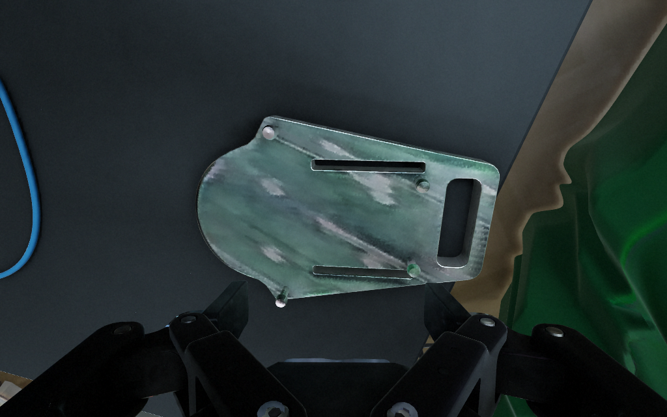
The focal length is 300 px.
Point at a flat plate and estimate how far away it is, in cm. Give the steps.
Pixel: (359, 228)
Edge pixels: (196, 193), (484, 255)
Size in the image = √((484 - 196)² + (255 - 193)²) = 295 px
Actual size ≈ 28.2 cm
Depth = focal length · actual size / size in the image = 300 · 28.2 / 295 = 28.7 cm
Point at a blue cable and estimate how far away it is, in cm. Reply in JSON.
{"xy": [28, 253], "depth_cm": 35.0}
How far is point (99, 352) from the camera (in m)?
0.083
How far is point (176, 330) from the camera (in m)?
0.095
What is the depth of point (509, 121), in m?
0.267
